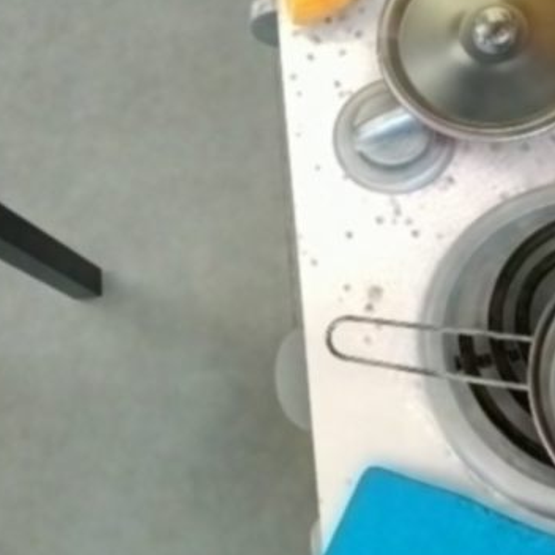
In three-dimensional space, how far apart are the surface at x=163, y=413 and the silver lid at x=461, y=63?
72.0cm
Now find how far the surface at x=84, y=316 is from the surface at x=48, y=366.
7.1cm
What's the z-distance of the surface at x=306, y=253 from the camera?
39.8cm
